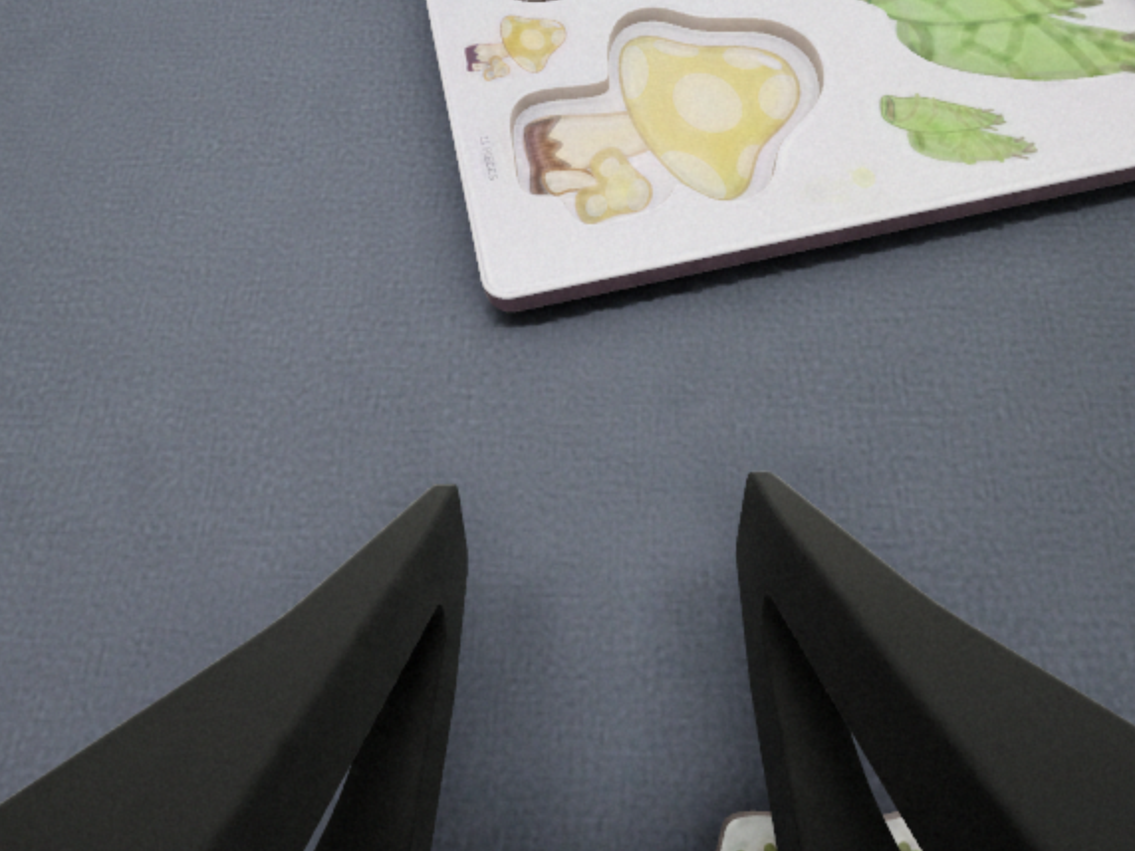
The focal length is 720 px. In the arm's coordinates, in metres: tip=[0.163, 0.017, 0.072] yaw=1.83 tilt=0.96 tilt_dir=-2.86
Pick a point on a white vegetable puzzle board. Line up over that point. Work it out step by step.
White vegetable puzzle board: at (939, 88)
Going straight down, the gripper lands at: (606, 560)
Gap right in the image: about 0.068 m
Gap up in the image: about 0.094 m
Image right, in the arm's axes = (cos(yaw), sin(yaw)) = (cos(1.83), sin(1.83)) = (-0.256, 0.967)
Image up, in the arm's axes = (-sin(yaw), cos(yaw)) = (-0.967, -0.256)
Move = gap right * image right + gap up * image up = 0.068 * (-0.256, 0.967) + 0.094 * (-0.967, -0.256) = (-0.108, 0.042) m
New position = tip + move = (0.163, 0.017) + (-0.108, 0.042) = (0.055, 0.059) m
Distance to move = sqrt((-0.108)^2 + 0.042^2) = 0.116 m
Already lined up (within 0.02 m)? 0.116 >= 0.02, so no
